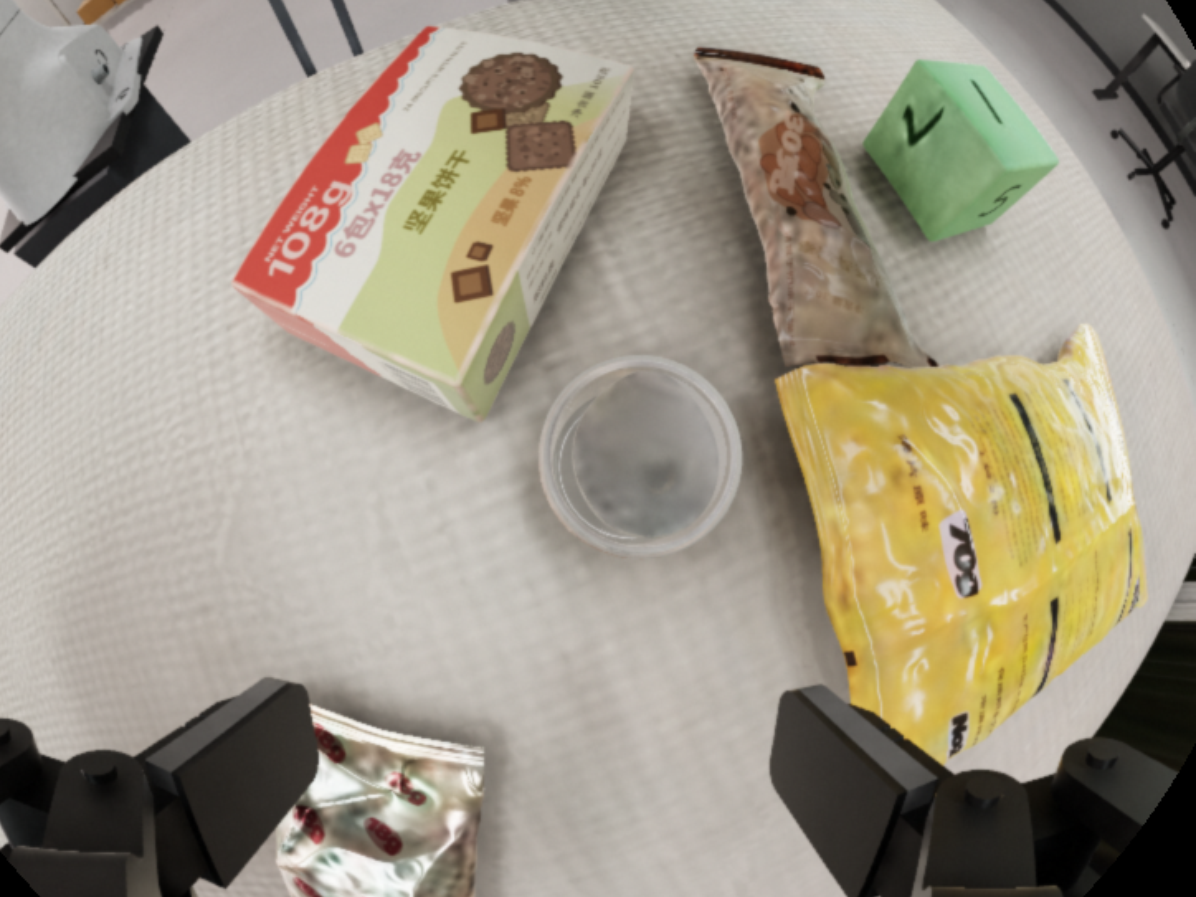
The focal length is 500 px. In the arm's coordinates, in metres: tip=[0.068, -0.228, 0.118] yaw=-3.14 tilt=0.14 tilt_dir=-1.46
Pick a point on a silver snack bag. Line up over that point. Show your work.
Silver snack bag: at (367, 869)
Going straight down, the gripper lands at: (555, 634)
Offset right in the image ≈ -0.065 m
Offset up in the image ≈ -0.093 m
Image right, in the arm's axes = (cos(yaw), sin(yaw)) = (cos(-3.14), sin(-3.14)) = (-1.000, -0.002)
Image up, in the arm's axes = (-sin(yaw), cos(yaw)) = (0.002, -1.000)
Move = offset right × image right + offset up × image up = -0.065 × (-1.000, -0.002) + (-0.093) × (0.002, -1.000) = (0.065, 0.093) m
Goal = tip + move = (0.068, -0.228) + (0.065, 0.093) = (0.133, -0.135) m
Distance to move = √(0.065² + 0.093²) = 0.113 m
Already lined up (within 0.02 m)? 0.113 ≥ 0.02, so no
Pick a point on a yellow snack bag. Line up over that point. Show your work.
Yellow snack bag: at (987, 560)
Going straight down, the gripper lands at: (555, 634)
Offset right in the image ≈ 0.150 m
Offset up in the image ≈ 0.017 m
Image right, in the arm's axes = (cos(yaw), sin(yaw)) = (cos(-3.14), sin(-3.14)) = (-1.000, -0.002)
Image up, in the arm's axes = (-sin(yaw), cos(yaw)) = (0.002, -1.000)
Move = offset right × image right + offset up × image up = 0.150 × (-1.000, -0.002) + 0.017 × (0.002, -1.000) = (-0.150, -0.017) m
Goal = tip + move = (0.068, -0.228) + (-0.150, -0.017) = (-0.082, -0.245) m
Distance to move = √((-0.150)² + (-0.017)²) = 0.151 m
Already lined up (within 0.02 m)? 0.151 ≥ 0.02, so no
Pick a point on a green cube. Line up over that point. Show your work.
Green cube: at (990, 149)
Going straight down, the gripper lands at: (555, 634)
Offset right in the image ≈ 0.189 m
Offset up in the image ≈ 0.181 m
Image right, in the arm's axes = (cos(yaw), sin(yaw)) = (cos(-3.14), sin(-3.14)) = (-1.000, -0.002)
Image up, in the arm's axes = (-sin(yaw), cos(yaw)) = (0.002, -1.000)
Move = offset right × image right + offset up × image up = 0.189 × (-1.000, -0.002) + 0.181 × (0.002, -1.000) = (-0.189, -0.181) m
Goal = tip + move = (0.068, -0.228) + (-0.189, -0.181) = (-0.121, -0.409) m
Distance to move = √((-0.189)² + (-0.181)²) = 0.262 m
Already lined up (within 0.02 m)? 0.262 ≥ 0.02, so no
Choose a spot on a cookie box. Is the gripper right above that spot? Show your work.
Cookie box: at (507, 149)
Going straight down, the gripper lands at: (555, 634)
Offset right in the image ≈ -0.016 m
Offset up in the image ≈ 0.163 m
Image right, in the arm's axes = (cos(yaw), sin(yaw)) = (cos(-3.14), sin(-3.14)) = (-1.000, -0.002)
Image up, in the arm's axes = (-sin(yaw), cos(yaw)) = (0.002, -1.000)
Move = offset right × image right + offset up × image up = -0.016 × (-1.000, -0.002) + 0.163 × (0.002, -1.000) = (0.016, -0.163) m
Goal = tip + move = (0.068, -0.228) + (0.016, -0.163) = (0.084, -0.391) m
Distance to move = √(0.016² + (-0.163)²) = 0.164 m
Lined up (within 0.02 m)? 0.164 ≥ 0.02, so no
